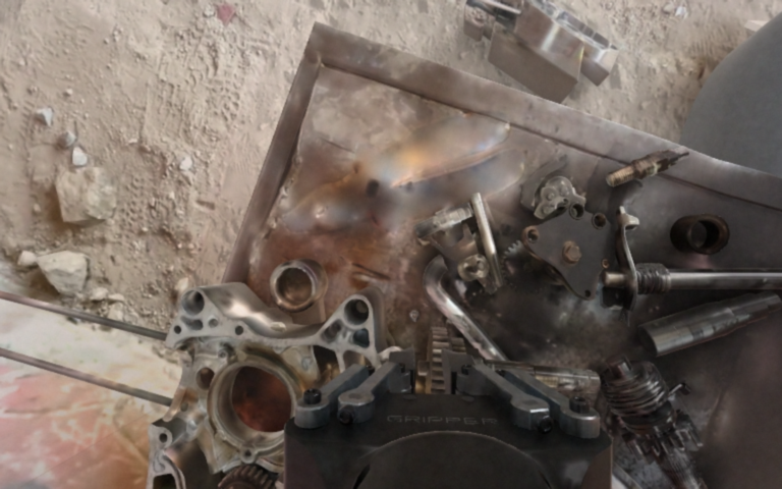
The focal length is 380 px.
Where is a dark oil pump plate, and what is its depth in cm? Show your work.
Position in the image: (564, 243)
Edges: (550, 283), (585, 210)
Span in the image = √((585 − 550)² + (283 − 210)²) = 81 px
Physical span ≈ 6.0 cm
Depth = focal length × physical span / span in the image = 380 × 6.0 / 81 = 28.1 cm
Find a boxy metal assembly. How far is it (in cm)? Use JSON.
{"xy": [568, 44], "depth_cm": 61.0}
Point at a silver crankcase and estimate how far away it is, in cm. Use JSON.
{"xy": [261, 337], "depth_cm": 26.5}
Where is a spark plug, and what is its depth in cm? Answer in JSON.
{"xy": [662, 160], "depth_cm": 27.6}
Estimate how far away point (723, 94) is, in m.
0.57
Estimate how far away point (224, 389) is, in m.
0.30
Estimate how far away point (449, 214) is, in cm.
29.4
